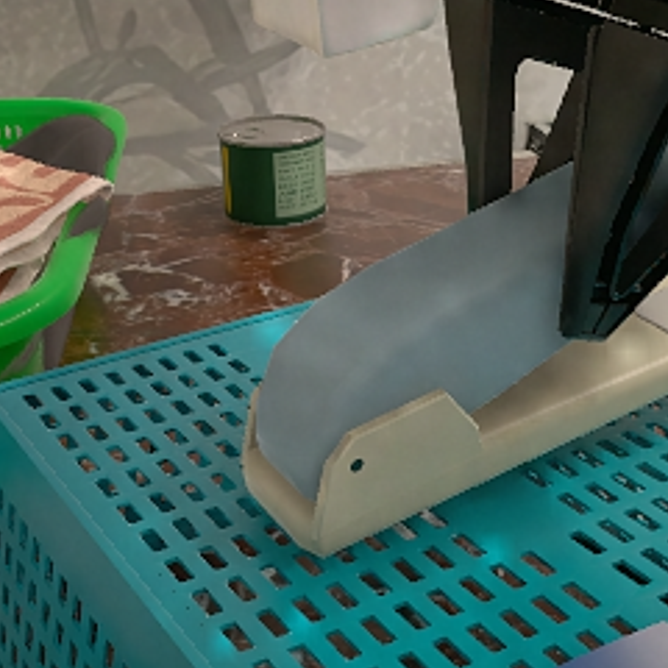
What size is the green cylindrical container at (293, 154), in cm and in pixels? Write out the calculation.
Actual span ≈ 7.0 cm
Opposite edges: (223, 172), (325, 169)
Span in the image = √((325 - 223)² + (172 - 169)²) = 102 px
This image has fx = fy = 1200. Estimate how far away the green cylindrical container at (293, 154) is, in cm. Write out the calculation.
Depth = focal length · actual span / span in the image = 1200 · 7.0 / 102 = 82.4 cm
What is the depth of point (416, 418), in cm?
28.3
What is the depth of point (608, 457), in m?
0.331
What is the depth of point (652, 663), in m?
0.240
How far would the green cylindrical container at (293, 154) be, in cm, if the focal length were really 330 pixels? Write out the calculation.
Depth = focal length · actual span / span in the image = 330 · 7.0 / 102 = 22.6 cm
